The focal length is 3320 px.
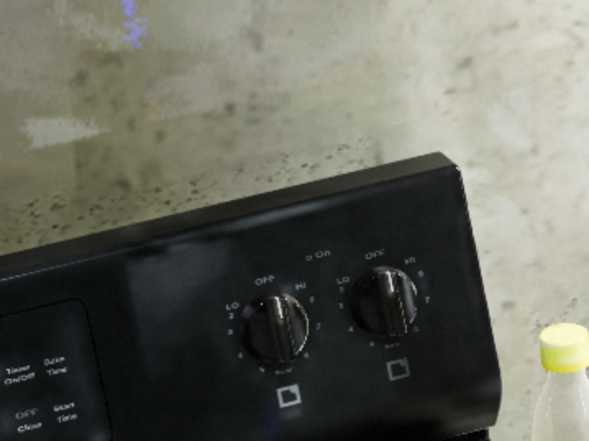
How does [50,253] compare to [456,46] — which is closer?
[50,253]

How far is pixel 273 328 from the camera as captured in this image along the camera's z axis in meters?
2.066

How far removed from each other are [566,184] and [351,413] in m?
0.261

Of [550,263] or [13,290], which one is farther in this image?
[550,263]

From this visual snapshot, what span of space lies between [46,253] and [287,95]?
0.210 metres

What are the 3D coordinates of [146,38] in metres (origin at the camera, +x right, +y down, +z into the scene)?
(-0.094, -0.116, 2.113)

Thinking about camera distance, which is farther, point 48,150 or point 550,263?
point 550,263

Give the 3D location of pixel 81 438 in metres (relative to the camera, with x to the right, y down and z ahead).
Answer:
(-0.132, 0.135, 2.050)

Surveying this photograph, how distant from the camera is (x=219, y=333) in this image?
6.801 ft

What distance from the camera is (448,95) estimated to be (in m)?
2.203

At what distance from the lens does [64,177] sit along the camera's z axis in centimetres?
212.7

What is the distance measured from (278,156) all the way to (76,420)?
24.3cm

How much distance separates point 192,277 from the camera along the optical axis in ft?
6.778

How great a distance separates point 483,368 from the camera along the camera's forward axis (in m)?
2.127

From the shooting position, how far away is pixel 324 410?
82.52 inches

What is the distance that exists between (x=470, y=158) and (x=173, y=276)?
10.39 inches

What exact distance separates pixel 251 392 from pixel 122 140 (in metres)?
0.187

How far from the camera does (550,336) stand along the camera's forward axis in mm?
2181

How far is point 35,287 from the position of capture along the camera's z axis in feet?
6.681

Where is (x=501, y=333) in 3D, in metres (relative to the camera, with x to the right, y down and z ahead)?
(0.142, 0.078, 2.282)

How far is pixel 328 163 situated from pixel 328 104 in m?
0.041
